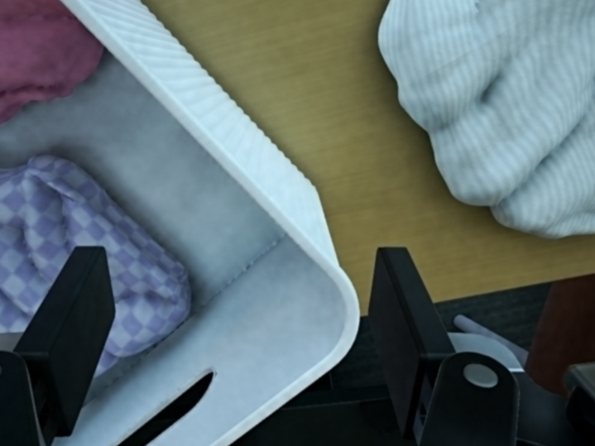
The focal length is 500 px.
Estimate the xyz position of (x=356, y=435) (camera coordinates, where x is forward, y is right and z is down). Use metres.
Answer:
(0.377, 0.042, 0.156)

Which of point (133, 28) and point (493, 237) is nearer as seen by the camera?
point (133, 28)

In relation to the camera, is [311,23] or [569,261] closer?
[311,23]

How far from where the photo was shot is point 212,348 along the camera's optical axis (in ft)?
0.912

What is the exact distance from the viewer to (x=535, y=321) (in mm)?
1217

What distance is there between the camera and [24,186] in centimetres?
27.9

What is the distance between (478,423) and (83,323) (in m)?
0.076

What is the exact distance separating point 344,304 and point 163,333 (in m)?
0.180

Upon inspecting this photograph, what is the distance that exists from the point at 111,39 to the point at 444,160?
209mm

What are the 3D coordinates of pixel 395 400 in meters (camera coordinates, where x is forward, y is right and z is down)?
(0.106, 0.020, 0.036)

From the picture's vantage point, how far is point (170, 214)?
0.333 metres

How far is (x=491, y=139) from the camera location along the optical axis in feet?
0.939

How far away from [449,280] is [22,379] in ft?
1.030

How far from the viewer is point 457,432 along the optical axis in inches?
2.87

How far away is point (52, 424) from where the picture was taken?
0.294 ft

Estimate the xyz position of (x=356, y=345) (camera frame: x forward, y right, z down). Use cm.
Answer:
(123.7, 14.0, 29.6)

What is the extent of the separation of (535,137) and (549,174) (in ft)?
0.095

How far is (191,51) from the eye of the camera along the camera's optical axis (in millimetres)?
302

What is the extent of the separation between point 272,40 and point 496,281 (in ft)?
0.713

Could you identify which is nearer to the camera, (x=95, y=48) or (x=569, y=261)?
(x=95, y=48)

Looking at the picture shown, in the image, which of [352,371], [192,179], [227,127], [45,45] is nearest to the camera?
[227,127]

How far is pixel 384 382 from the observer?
1271 millimetres

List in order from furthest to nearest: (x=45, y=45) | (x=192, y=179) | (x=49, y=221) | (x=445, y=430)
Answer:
(x=192, y=179), (x=49, y=221), (x=45, y=45), (x=445, y=430)
